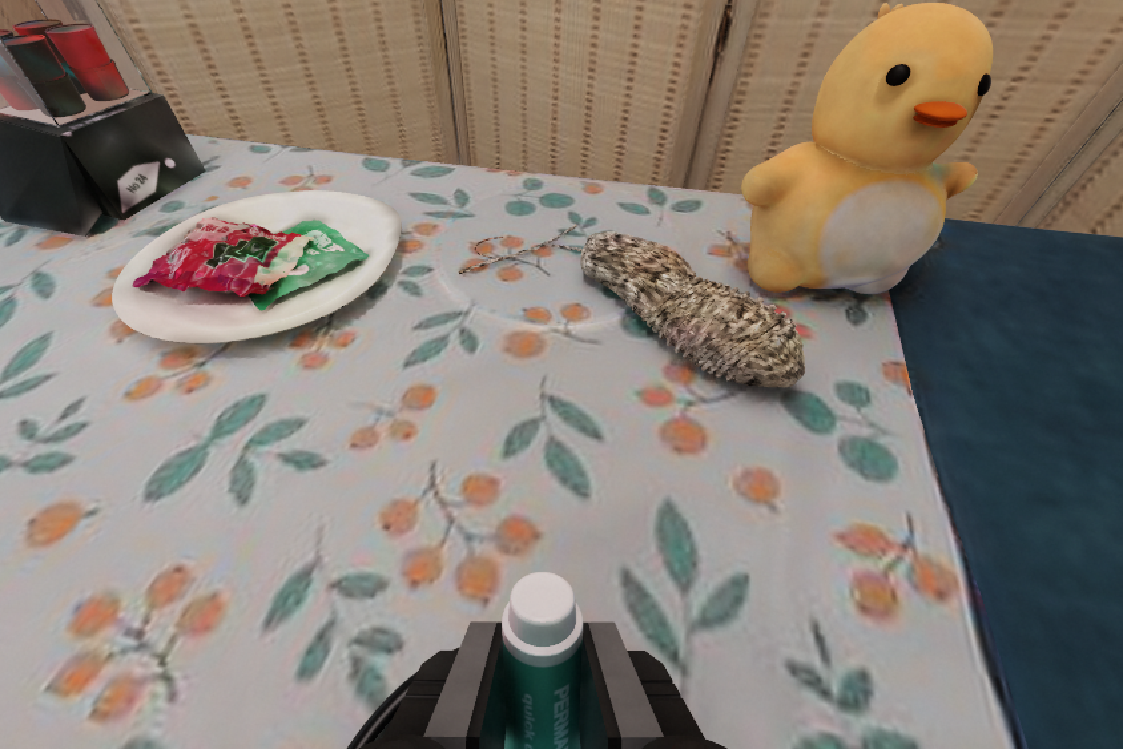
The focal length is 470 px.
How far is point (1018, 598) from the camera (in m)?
0.22
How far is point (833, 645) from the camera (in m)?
0.20
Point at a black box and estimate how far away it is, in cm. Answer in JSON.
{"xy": [57, 170], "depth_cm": 40.3}
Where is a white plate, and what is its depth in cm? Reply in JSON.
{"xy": [309, 305], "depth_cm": 35.6}
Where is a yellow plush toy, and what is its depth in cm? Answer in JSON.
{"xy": [872, 193], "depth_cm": 31.3}
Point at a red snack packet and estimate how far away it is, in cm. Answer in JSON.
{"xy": [212, 254], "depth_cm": 36.7}
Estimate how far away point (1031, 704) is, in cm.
19.1
